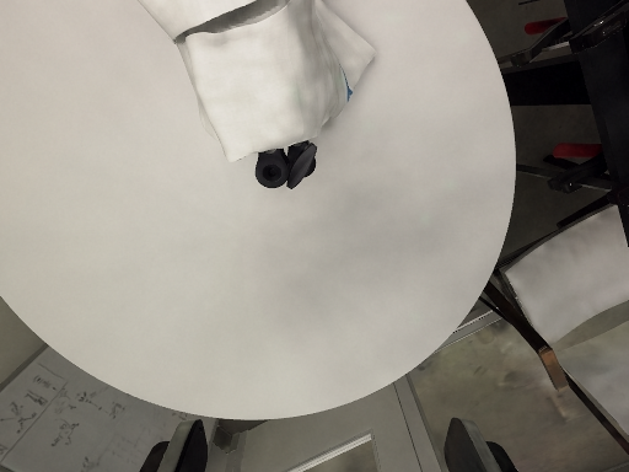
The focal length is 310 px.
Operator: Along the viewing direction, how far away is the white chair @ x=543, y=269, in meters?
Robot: 0.899
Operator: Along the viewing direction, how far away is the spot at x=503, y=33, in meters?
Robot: 1.031
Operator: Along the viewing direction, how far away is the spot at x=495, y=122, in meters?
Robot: 0.458
